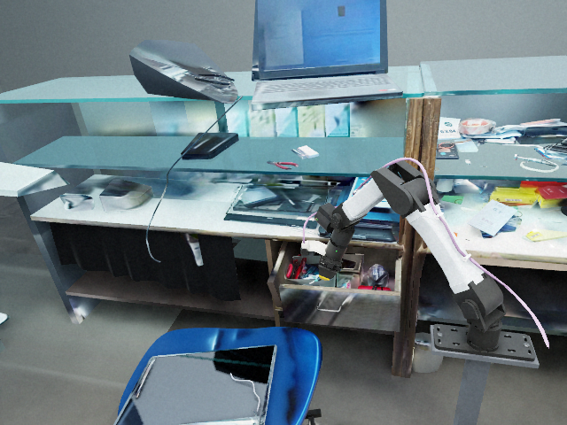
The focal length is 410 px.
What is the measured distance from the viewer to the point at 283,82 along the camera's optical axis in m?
1.214

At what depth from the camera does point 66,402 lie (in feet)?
5.167

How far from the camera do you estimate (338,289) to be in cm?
122.6

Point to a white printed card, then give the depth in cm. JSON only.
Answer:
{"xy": [493, 214], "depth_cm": 130.3}

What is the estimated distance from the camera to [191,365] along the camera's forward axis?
3.435 feet

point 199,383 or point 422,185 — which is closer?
point 422,185

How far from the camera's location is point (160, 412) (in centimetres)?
93.5

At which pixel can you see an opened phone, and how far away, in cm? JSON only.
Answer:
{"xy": [448, 152], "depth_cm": 125.9}

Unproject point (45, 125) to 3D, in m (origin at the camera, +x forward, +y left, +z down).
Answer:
(1.709, 0.995, -0.365)

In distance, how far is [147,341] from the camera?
182.1 centimetres

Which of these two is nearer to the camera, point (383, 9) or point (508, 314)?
point (383, 9)

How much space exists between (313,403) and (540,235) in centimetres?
94.7

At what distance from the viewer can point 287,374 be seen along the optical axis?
3.288 feet

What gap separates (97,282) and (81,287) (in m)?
0.073

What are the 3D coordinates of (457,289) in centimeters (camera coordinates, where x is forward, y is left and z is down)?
(86.7, -36.9, 16.4)

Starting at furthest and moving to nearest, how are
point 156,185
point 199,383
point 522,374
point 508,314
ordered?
point 156,185, point 522,374, point 508,314, point 199,383

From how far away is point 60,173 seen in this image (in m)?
1.799

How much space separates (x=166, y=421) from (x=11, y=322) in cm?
153.3

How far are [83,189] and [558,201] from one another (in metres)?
1.876

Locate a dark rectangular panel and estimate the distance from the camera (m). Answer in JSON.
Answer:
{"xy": [311, 202], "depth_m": 1.524}
